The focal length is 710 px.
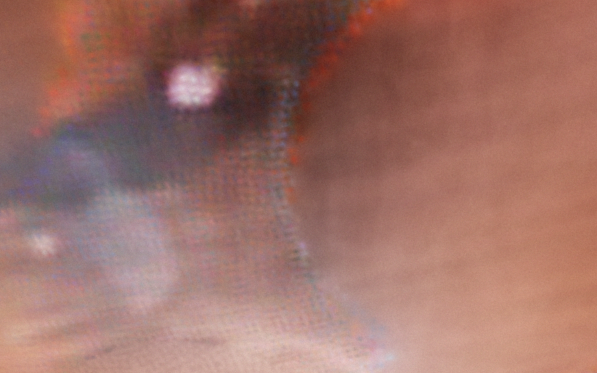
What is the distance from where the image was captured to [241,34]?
0.098 m

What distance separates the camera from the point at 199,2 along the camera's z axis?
9.6 cm

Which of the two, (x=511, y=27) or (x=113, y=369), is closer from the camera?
(x=511, y=27)

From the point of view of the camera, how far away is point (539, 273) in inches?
4.51

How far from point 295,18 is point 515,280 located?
5.5 centimetres

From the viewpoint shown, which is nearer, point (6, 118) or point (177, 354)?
point (6, 118)

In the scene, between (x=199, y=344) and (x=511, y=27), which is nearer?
(x=511, y=27)

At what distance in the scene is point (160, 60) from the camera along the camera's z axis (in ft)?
0.331

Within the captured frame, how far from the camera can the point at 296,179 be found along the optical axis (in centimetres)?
10.9

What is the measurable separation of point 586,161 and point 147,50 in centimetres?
6.5

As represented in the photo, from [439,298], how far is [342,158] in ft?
0.100

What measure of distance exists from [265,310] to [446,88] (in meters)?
0.049

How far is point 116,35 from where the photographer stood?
99mm

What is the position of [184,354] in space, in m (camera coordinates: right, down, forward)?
(-0.021, 0.030, 0.128)

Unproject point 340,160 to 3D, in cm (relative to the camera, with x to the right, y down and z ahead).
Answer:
(0.6, -0.4, 10.7)

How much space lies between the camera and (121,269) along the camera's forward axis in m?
0.119

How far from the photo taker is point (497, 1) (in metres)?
0.094

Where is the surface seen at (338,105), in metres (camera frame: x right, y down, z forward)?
(0.006, -0.012, 0.103)

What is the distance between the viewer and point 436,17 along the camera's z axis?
9.6cm

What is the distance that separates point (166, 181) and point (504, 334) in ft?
0.204
